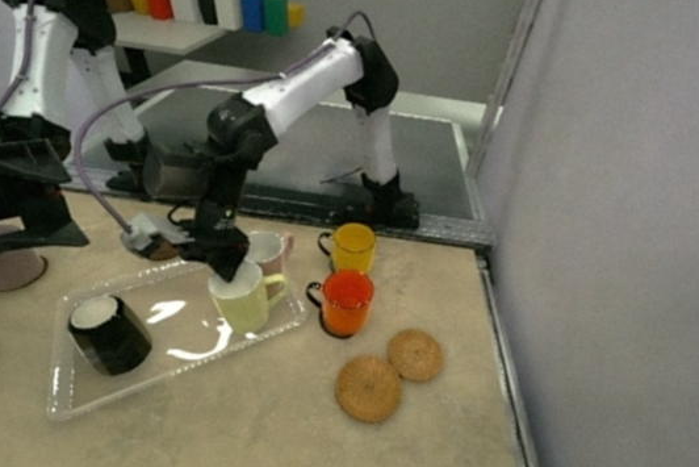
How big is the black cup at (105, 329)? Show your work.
Physical size ≈ 13.0 cm
Endpoints: (84, 301), (135, 368)
Apparent size = √((135 − 84)² + (368 − 301)²) = 84 px
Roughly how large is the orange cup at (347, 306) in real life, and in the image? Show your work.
Physical size ≈ 11.4 cm
Endpoints: (331, 273), (359, 329)
Apparent size = √((359 − 331)² + (329 − 273)²) = 63 px
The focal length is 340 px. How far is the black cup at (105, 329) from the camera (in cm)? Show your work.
Depth = focal length × physical size / apparent size = 340 × 13.0 / 84 = 52.6 cm
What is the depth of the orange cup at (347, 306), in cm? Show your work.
Depth = focal length × physical size / apparent size = 340 × 11.4 / 63 = 61.5 cm
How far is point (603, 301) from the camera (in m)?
0.46
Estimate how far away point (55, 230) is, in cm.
46.4
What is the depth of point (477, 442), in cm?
51.5
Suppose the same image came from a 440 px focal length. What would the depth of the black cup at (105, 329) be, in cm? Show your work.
Depth = focal length × physical size / apparent size = 440 × 13.0 / 84 = 68.1 cm
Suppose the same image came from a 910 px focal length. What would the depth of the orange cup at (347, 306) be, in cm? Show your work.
Depth = focal length × physical size / apparent size = 910 × 11.4 / 63 = 164.7 cm
